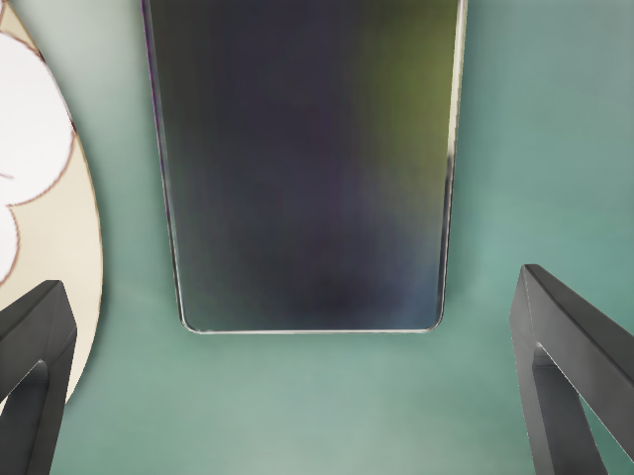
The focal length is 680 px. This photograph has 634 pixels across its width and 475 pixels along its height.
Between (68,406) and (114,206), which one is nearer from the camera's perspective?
(114,206)

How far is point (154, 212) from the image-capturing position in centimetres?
17.9

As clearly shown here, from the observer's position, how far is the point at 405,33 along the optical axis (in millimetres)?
148

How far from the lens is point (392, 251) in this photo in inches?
6.75

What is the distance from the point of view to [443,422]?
208mm

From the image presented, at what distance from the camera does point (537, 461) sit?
0.116 m

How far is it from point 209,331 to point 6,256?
2.26 inches

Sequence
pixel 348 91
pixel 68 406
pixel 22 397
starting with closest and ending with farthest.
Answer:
pixel 22 397
pixel 348 91
pixel 68 406

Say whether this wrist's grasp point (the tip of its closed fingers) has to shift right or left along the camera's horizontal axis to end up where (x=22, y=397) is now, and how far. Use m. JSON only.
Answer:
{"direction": "left", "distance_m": 0.045}

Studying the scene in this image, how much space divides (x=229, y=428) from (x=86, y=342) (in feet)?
0.166

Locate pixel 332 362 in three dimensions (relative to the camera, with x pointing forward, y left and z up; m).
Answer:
(0.199, -0.004, -0.036)

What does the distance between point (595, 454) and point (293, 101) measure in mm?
94

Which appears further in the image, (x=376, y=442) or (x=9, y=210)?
(x=376, y=442)

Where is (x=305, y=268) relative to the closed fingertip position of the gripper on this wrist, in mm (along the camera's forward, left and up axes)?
(46, -2, 3)

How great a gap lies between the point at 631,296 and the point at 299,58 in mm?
112

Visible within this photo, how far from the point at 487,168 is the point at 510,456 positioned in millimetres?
96

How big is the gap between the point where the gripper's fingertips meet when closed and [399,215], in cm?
4.9

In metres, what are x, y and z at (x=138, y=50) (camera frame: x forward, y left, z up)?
(0.161, 0.042, 0.044)

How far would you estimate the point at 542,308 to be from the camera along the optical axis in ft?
0.367

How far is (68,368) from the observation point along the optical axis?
12.8 centimetres

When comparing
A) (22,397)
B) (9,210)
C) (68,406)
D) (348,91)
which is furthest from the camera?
(68,406)

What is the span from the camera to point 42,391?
0.384 feet

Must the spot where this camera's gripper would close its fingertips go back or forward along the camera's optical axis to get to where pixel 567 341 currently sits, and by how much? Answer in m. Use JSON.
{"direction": "back", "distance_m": 0.026}

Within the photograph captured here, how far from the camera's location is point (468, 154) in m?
0.171

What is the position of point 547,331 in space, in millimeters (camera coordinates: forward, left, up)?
(110, -37, -15)

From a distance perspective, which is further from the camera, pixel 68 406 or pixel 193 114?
pixel 68 406
